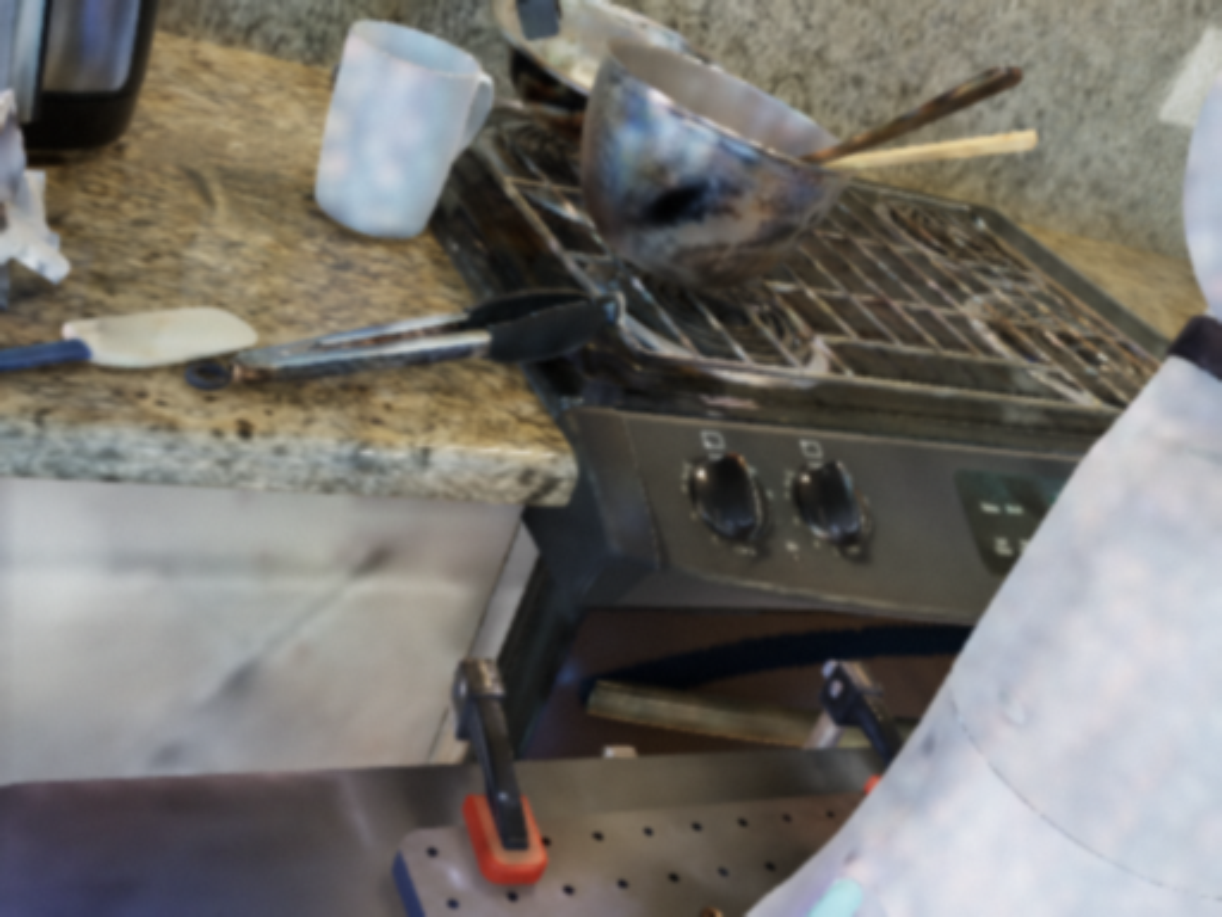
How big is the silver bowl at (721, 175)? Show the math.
True size ~ 17.1 cm
Edge pixels: (585, 120), (811, 233)
Size in pixels = sqrt((811 - 585)**2 + (233 - 120)**2) = 253 px
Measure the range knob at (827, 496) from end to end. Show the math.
True size ~ 5.4 cm
Edge pixels: (813, 468), (852, 546)
Size in pixels = sqrt((852 - 813)**2 + (546 - 468)**2) = 87 px
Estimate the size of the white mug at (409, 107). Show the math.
True size ~ 14.7 cm
Edge pixels: (376, 236), (429, 33)
Size in pixels = sqrt((429 - 376)**2 + (236 - 33)**2) = 210 px
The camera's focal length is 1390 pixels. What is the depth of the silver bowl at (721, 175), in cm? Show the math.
Distance from the camera = focal length * true size / size in pixels = 1390 * 17.1 / 253 = 93.9 cm
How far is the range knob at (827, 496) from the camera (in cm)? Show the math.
Distance from the camera = focal length * true size / size in pixels = 1390 * 5.4 / 87 = 86.3 cm
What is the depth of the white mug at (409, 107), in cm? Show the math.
Distance from the camera = focal length * true size / size in pixels = 1390 * 14.7 / 210 = 97.3 cm
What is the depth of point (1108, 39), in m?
1.560
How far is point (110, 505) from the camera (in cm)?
71.7
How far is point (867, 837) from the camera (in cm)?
43.4
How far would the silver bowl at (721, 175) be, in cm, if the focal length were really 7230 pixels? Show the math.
Distance from the camera = focal length * true size / size in pixels = 7230 * 17.1 / 253 = 488.7 cm
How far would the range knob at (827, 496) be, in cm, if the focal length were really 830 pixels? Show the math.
Distance from the camera = focal length * true size / size in pixels = 830 * 5.4 / 87 = 51.5 cm
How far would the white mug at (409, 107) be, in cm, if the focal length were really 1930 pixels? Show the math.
Distance from the camera = focal length * true size / size in pixels = 1930 * 14.7 / 210 = 135.1 cm
